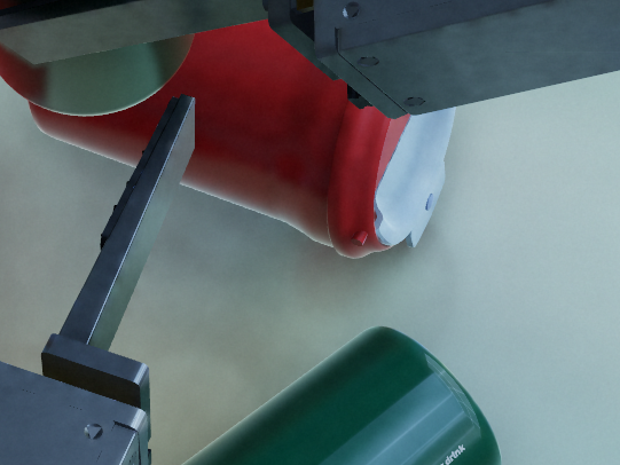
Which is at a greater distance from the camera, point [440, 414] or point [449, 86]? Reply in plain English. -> When point [440, 414] and point [449, 86] are compared by camera distance, the farther is point [440, 414].
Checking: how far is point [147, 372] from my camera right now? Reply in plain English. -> Point [147, 372] has a depth from the camera of 59.7 cm.
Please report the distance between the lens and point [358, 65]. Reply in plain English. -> From the lens, point [358, 65] is about 57.6 cm away.
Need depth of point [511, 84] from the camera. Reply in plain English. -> Along the camera's viewing axis, point [511, 84] is 58.7 cm out.
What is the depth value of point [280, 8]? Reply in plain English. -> Relative to the camera, point [280, 8] sits at a depth of 58.4 cm.
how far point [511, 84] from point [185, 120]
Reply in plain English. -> The direct distance between point [511, 84] and point [185, 120] works out to 10.5 cm.
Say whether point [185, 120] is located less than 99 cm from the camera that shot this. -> Yes.
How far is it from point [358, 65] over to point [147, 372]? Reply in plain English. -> A straight line from point [358, 65] to point [147, 372] would be 9.5 cm long.
